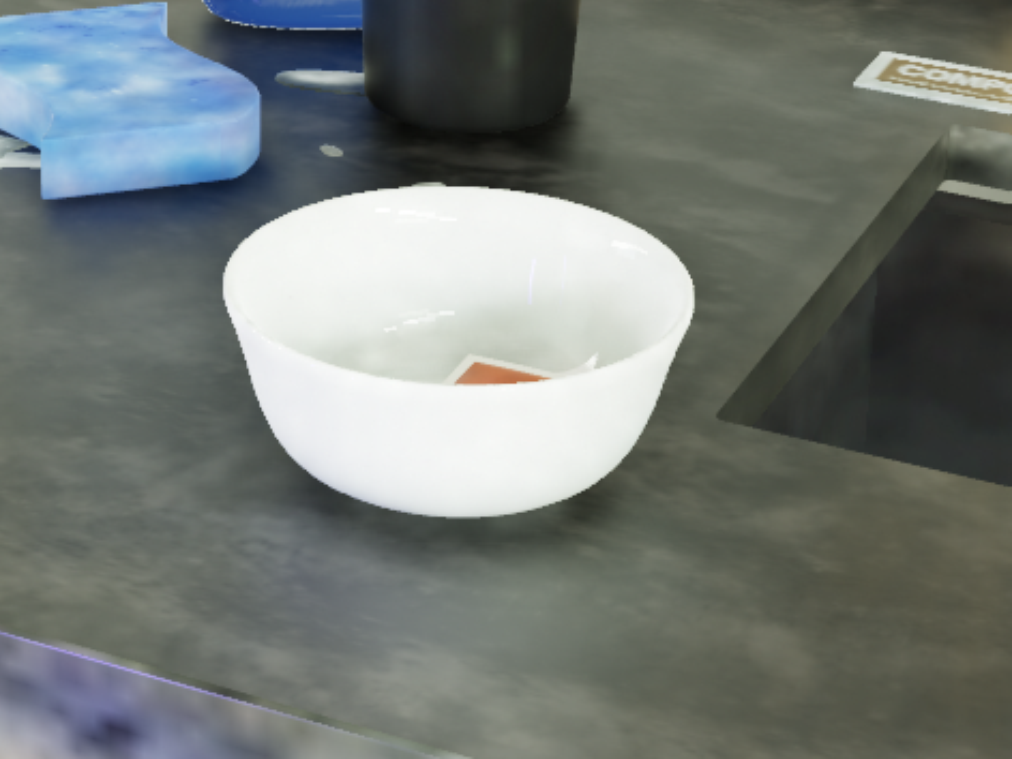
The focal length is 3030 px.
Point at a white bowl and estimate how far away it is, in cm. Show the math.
Position in the image: (324, 290)
Edge pixels: (244, 351), (675, 351)
Apparent size = 675 - 244 = 431 px
True size ~ 10.5 cm
Distance = focal length * true size / apparent size = 3030 * 10.5 / 431 = 73.8 cm
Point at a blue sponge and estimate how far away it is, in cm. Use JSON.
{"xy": [99, 125], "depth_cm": 94.0}
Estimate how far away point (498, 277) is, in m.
0.821
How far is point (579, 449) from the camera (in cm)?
73.8
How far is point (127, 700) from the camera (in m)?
0.703
